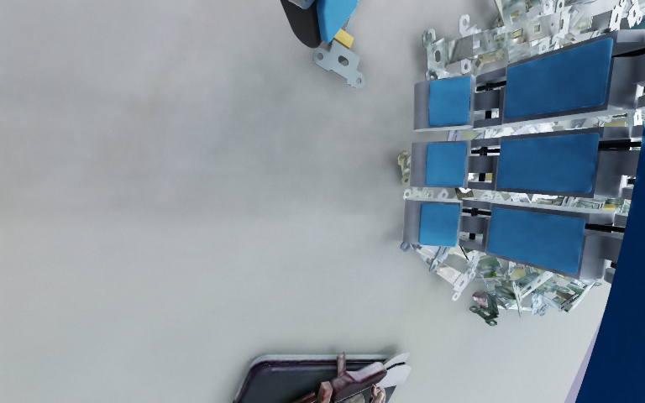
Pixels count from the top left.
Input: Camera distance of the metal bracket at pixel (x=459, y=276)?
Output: The estimated depth of the metal bracket at pixel (x=459, y=276) from the camera is 229mm.
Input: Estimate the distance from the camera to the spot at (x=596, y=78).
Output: From the look of it, the spot at (x=596, y=78) is 88mm from the camera.
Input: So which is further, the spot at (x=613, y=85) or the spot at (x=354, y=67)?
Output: Between the spot at (x=354, y=67) and the spot at (x=613, y=85), the one that lies farther from the camera is the spot at (x=354, y=67).
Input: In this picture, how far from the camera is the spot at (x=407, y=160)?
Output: The spot at (x=407, y=160) has a depth from the camera of 185mm.
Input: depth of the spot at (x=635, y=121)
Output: The depth of the spot at (x=635, y=121) is 255mm.
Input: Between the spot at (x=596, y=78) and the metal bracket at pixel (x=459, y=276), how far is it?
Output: As the crow flies, the metal bracket at pixel (x=459, y=276) to the spot at (x=596, y=78) is 184mm.
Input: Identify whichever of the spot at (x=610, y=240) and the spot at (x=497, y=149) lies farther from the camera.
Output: Between the spot at (x=610, y=240) and the spot at (x=497, y=149), the greater distance from the camera belongs to the spot at (x=497, y=149).
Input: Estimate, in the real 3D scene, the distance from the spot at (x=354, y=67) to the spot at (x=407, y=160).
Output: The real-world distance between the spot at (x=354, y=67) and the spot at (x=407, y=160) is approximately 80mm.
